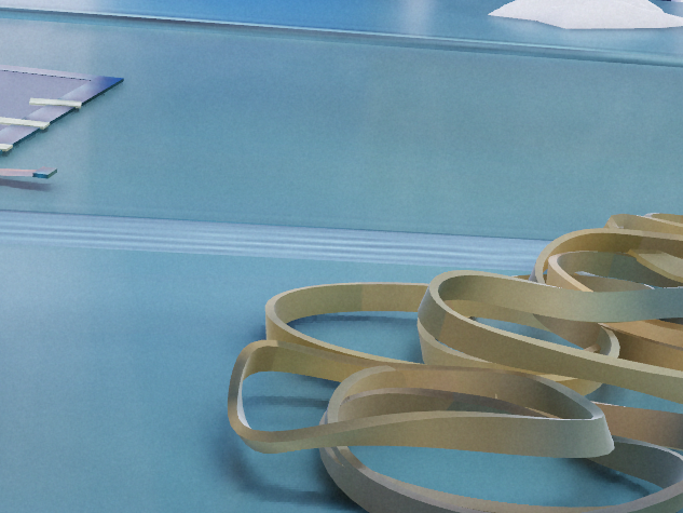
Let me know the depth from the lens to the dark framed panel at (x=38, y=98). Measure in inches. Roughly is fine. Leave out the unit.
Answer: 26
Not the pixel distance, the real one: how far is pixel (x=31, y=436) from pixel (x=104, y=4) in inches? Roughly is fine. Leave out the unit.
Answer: 26
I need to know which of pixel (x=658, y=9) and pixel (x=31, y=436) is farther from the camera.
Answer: pixel (x=658, y=9)
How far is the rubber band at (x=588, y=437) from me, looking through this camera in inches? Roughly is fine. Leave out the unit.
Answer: 12
